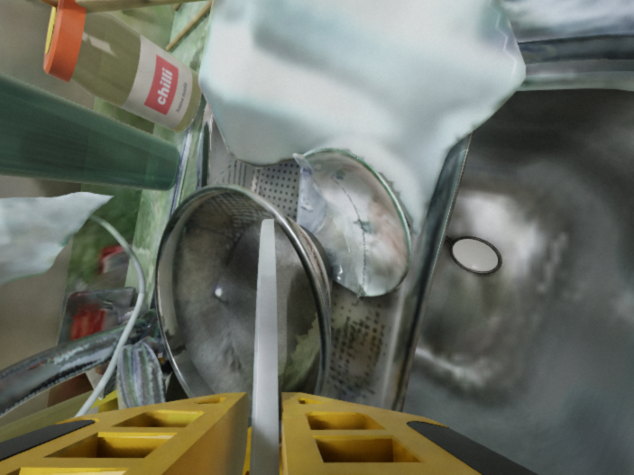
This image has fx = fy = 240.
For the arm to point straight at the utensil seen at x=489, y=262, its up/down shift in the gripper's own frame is 1 inch up.
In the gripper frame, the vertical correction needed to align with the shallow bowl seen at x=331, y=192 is 3 inches up.
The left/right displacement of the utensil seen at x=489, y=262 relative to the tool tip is 8 inches to the right.
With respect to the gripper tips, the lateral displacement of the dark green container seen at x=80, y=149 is 6 inches to the left.
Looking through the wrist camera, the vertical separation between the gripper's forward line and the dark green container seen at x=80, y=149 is 5 inches up.
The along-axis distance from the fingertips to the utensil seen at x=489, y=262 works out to 7 inches.
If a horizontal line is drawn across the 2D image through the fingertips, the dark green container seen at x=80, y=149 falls above it.
